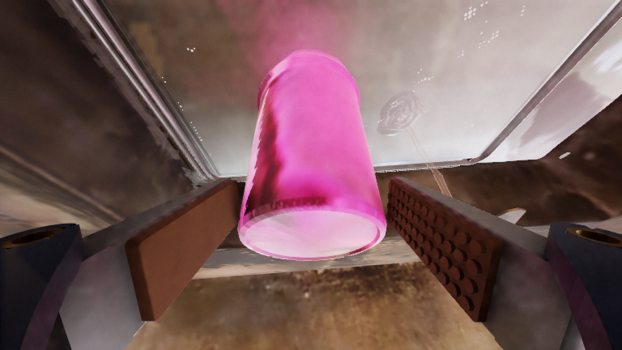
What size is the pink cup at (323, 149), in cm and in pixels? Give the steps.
Real size ≈ 14.6 cm
Edge pixels: (307, 260), (337, 59)
Apparent size = √((337 − 307)² + (260 − 59)²) = 203 px
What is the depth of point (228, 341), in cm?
32.1
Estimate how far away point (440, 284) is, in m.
0.365
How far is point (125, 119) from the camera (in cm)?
20.7
